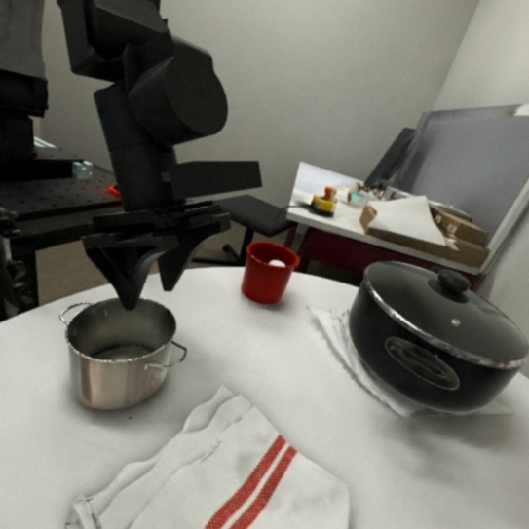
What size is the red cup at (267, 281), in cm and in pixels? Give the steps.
Physical span ≈ 11.5 cm
Edge pixels: (264, 304), (274, 243)
Span in the image = √((274 − 264)² + (304 − 243)²) = 62 px
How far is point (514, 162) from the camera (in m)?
1.150
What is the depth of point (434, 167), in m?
1.817
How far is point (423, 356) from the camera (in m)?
0.324
